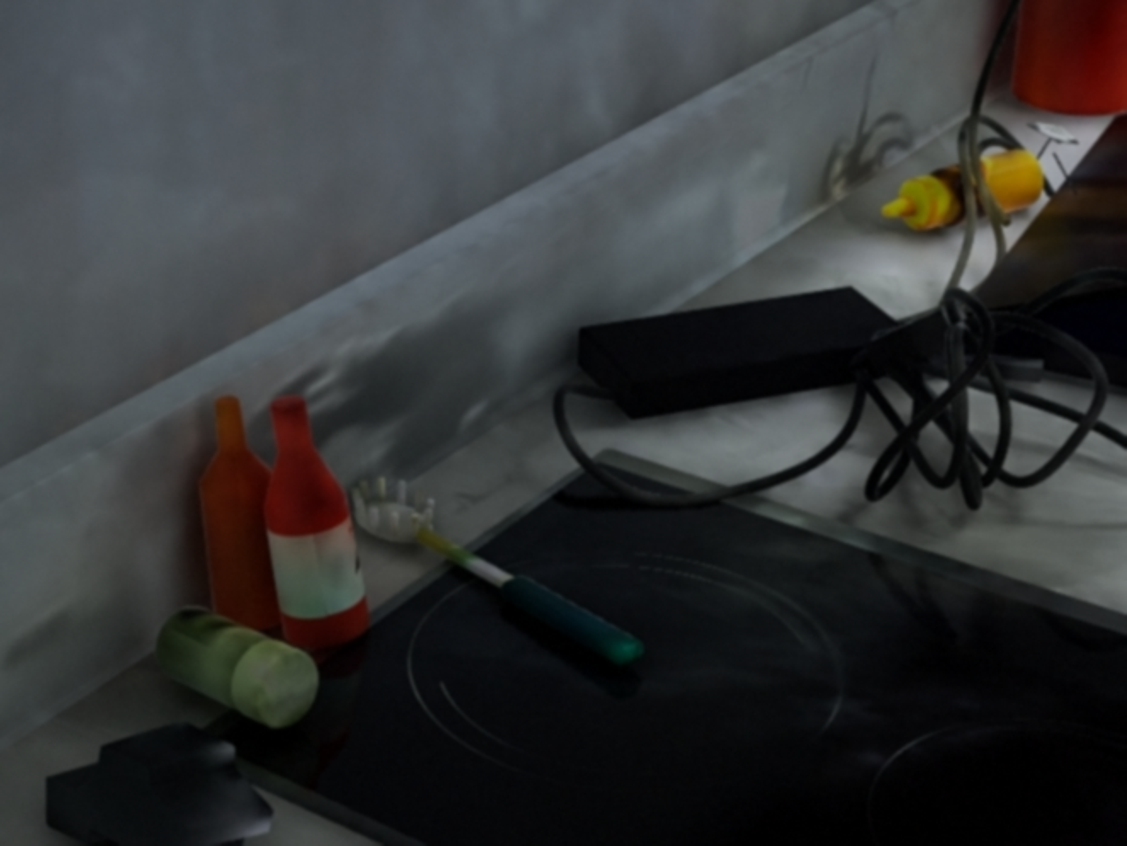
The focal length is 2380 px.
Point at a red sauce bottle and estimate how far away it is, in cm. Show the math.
Location: (327, 552)
Opposite edges: (288, 396), (330, 646)
Span in the image = √((330 - 288)² + (646 - 396)²) = 254 px
Physical span ≈ 10.7 cm
Distance = focal length × physical span / span in the image = 2380 × 10.7 / 254 = 100.3 cm
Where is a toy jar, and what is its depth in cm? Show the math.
Location: (252, 683)
Opposite edges: (218, 700), (253, 631)
Span in the image = √((253 - 218)² + (700 - 631)²) = 77 px
Physical span ≈ 3.0 cm
Distance = focal length × physical span / span in the image = 2380 × 3.0 / 77 = 92.7 cm
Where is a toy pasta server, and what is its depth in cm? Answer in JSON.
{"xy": [605, 635], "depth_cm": 97.4}
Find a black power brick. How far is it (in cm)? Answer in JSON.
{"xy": [690, 375], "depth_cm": 118.3}
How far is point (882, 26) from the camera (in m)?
1.455
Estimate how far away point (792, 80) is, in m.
1.370
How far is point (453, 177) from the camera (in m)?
1.135
